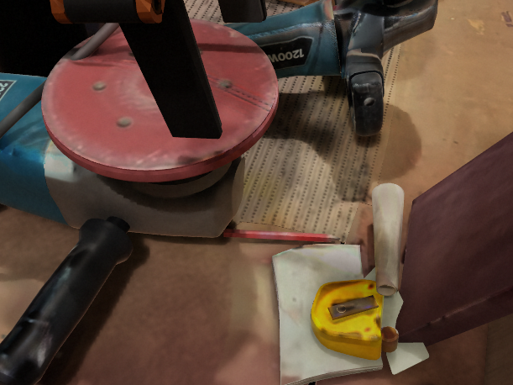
(1) Does the yellow tape measure measure wider than 2 cm across? (Y/N)
Solution: Y.
(2) Find the distance between the red pencil at pixel <250, 233> and the yellow tape measure at pixel <358, 329>. Give it in centimetres. Reply in plain English.
Solution: In the real scene, the red pencil at pixel <250, 233> and the yellow tape measure at pixel <358, 329> are separated by 12.8 cm, point to point.
(3) Along the viewing direction, how far away is the red pencil in centimetres? Reply in plain English.
Solution: The red pencil has a depth from the camera of 47.2 cm.
